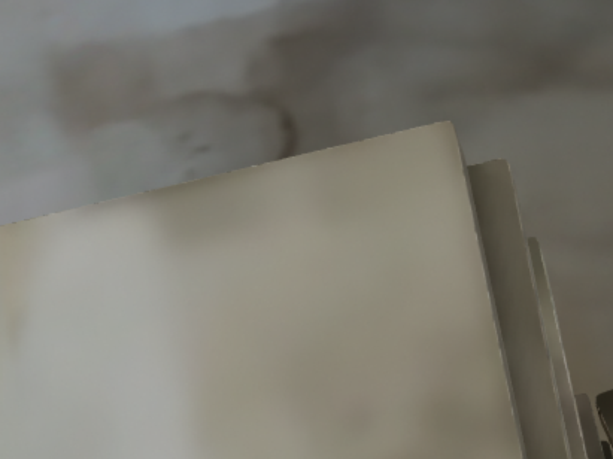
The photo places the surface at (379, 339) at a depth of 0.417 meters.
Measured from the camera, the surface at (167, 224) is 0.432 meters away.
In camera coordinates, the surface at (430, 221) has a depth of 0.423 meters.
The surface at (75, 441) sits 0.421 meters from the camera.
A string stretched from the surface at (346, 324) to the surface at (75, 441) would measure 0.054 meters.
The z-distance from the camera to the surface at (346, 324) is 0.419 meters.
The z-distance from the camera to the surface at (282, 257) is 0.426 meters.
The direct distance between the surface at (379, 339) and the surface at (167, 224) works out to 0.047 meters.
